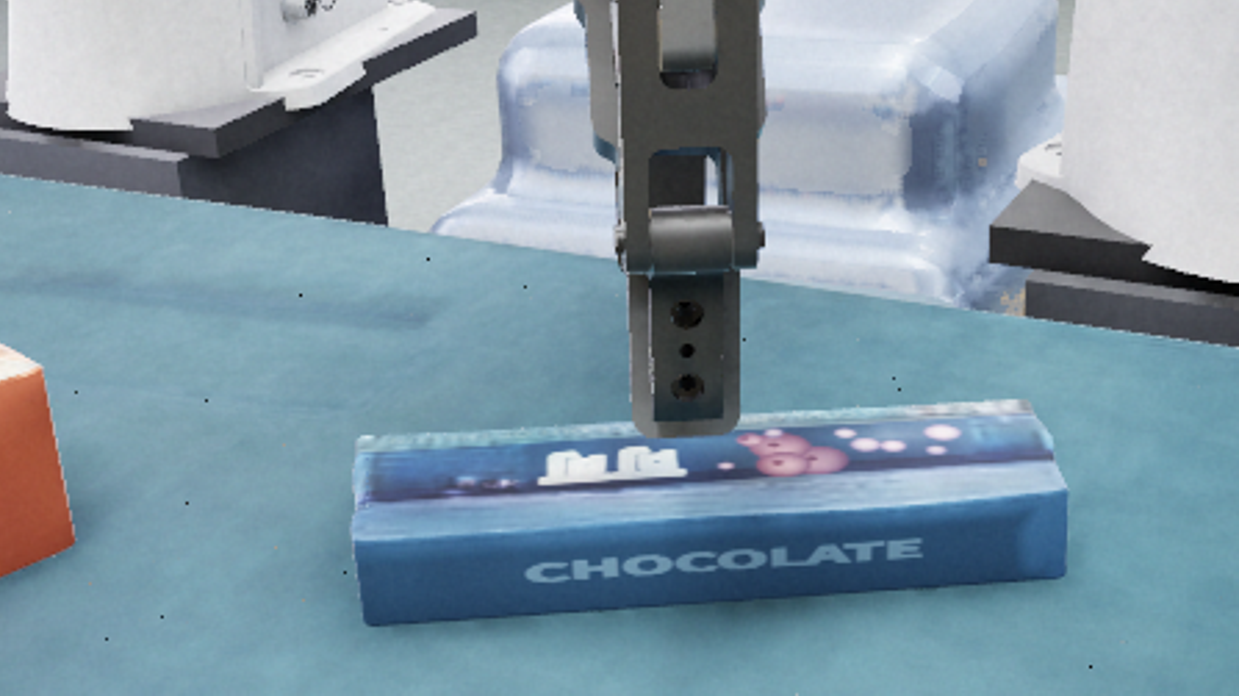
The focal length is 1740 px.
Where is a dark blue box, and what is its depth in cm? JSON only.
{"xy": [425, 511], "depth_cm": 39.5}
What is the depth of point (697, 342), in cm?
33.9
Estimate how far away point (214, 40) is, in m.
0.753
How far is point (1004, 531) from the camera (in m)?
0.385
